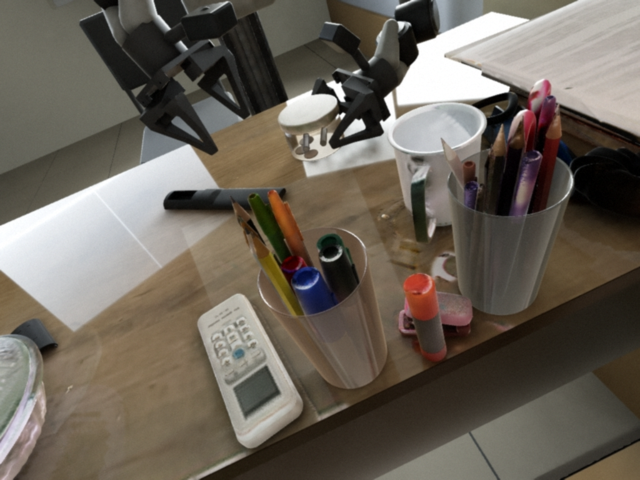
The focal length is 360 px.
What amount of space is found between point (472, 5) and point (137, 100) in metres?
1.818

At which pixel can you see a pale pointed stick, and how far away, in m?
(451, 159), 0.235 m

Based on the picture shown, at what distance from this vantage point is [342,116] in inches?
24.00

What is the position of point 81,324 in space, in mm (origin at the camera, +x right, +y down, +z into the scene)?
(-285, 100, 430)

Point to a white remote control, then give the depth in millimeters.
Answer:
(262,399), 281 millimeters

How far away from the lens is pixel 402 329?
0.994 ft

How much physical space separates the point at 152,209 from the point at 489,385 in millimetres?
552

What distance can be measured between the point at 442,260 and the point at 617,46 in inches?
10.52

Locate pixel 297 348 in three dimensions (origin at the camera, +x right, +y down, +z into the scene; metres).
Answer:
(-0.020, 0.098, 0.325)

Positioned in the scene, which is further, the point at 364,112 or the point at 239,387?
the point at 364,112

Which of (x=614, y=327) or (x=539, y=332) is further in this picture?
(x=614, y=327)

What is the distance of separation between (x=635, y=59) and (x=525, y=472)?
0.856 m

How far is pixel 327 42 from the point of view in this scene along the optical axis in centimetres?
49.2

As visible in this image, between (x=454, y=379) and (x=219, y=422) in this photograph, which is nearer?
(x=219, y=422)

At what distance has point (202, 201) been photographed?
1.709 feet

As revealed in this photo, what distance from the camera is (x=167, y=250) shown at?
0.484m

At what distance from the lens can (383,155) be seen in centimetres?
49.7

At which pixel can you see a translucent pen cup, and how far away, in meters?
(523, 252), 0.232 meters

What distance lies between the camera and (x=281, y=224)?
8.43 inches

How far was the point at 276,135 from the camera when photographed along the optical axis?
62.9cm
